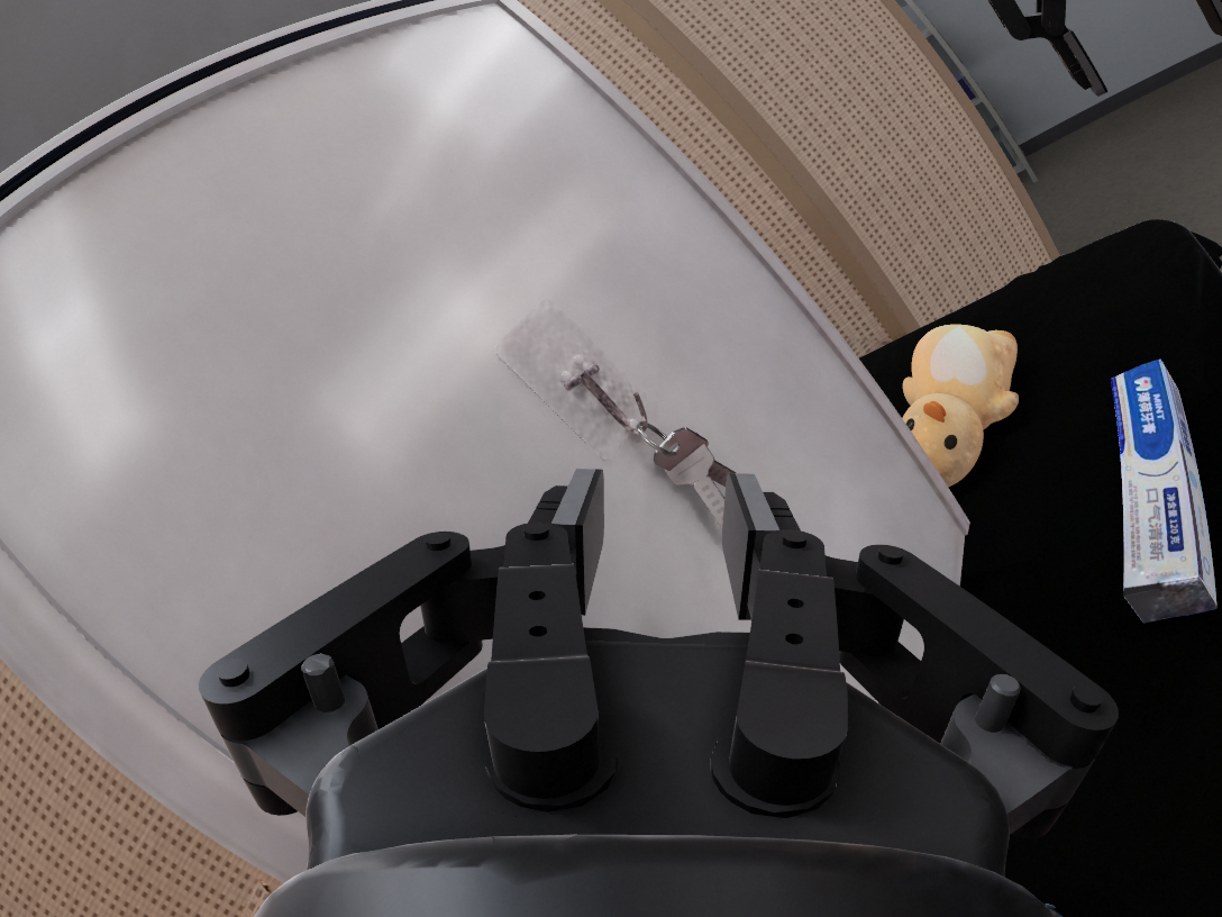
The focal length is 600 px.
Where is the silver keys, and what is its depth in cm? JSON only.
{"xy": [680, 464], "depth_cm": 23.8}
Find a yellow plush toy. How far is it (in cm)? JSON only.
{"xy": [942, 381], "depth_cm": 55.2}
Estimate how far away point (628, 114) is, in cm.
29.9
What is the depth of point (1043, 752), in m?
0.065
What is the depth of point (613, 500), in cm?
22.2
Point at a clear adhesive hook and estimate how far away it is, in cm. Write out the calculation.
Pixel: (567, 356)
Edge pixels: (519, 322), (629, 433)
Apparent size = √((629 − 519)² + (433 − 322)²) = 156 px
True size ≈ 6.1 cm
Depth = focal length × true size ÷ apparent size = 600 × 6.1 ÷ 156 = 23.5 cm
